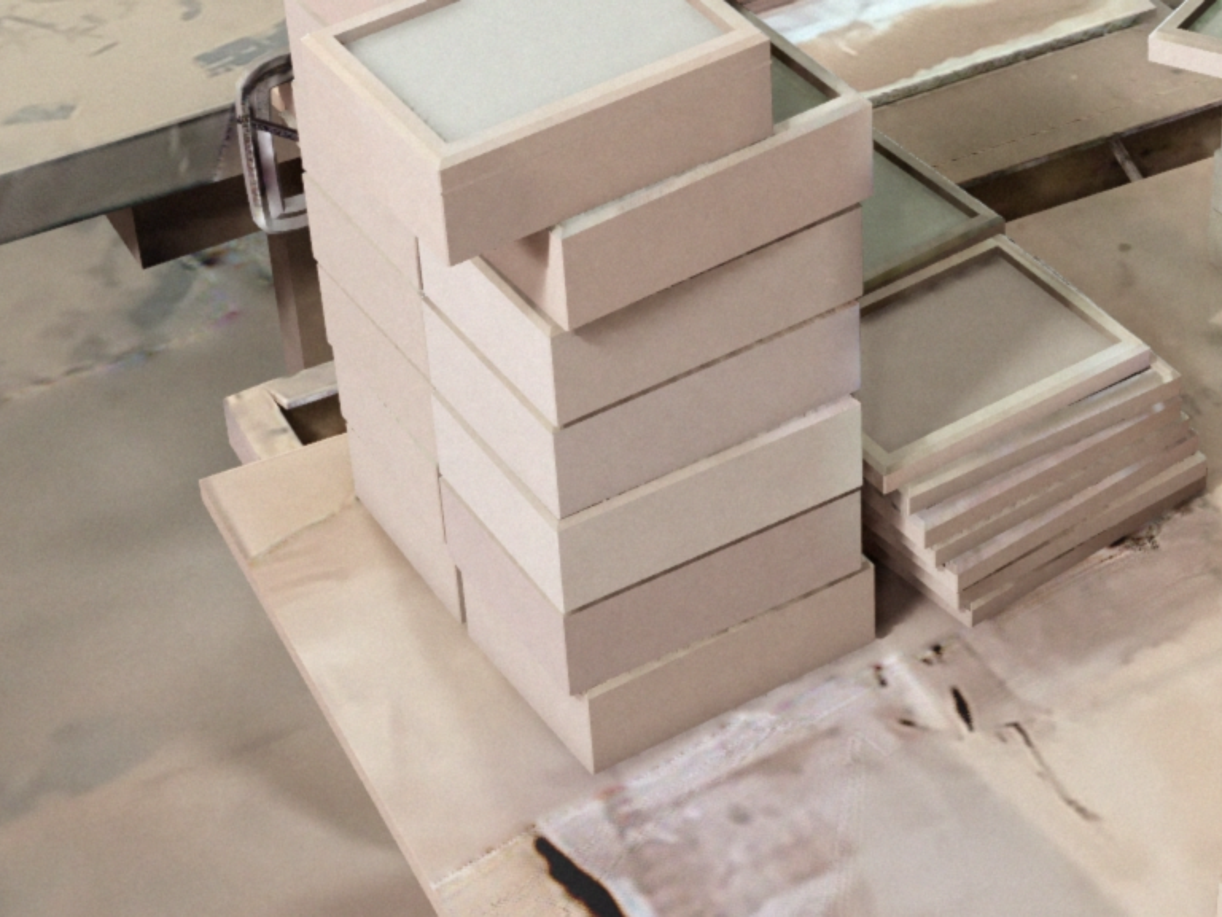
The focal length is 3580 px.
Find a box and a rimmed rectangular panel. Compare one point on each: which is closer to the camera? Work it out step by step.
Box: pixel (602, 366), depth ≈ 169.7 cm
Rimmed rectangular panel: pixel (988, 325), depth ≈ 194.8 cm
Compare the depths: 169.7 < 194.8
Answer: box
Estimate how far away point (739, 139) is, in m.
1.67
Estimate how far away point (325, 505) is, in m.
2.03
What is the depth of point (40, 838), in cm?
293.1
